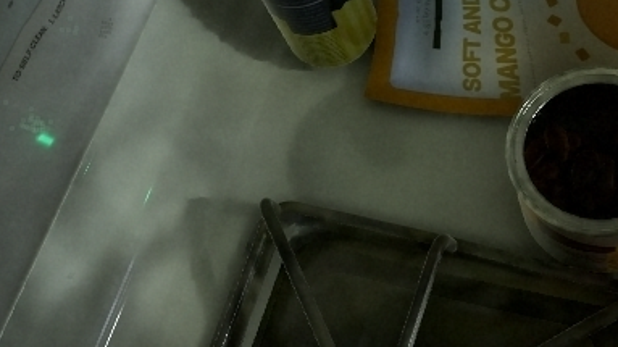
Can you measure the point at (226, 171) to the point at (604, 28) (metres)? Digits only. 0.230
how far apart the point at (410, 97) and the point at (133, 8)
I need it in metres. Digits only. 0.171
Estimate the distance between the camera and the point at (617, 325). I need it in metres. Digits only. 0.434
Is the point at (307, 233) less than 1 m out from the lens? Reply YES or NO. YES
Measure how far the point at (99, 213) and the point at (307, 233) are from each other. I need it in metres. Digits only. 0.113
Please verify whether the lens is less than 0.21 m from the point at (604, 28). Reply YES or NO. NO
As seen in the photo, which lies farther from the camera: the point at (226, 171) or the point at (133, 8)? point at (226, 171)
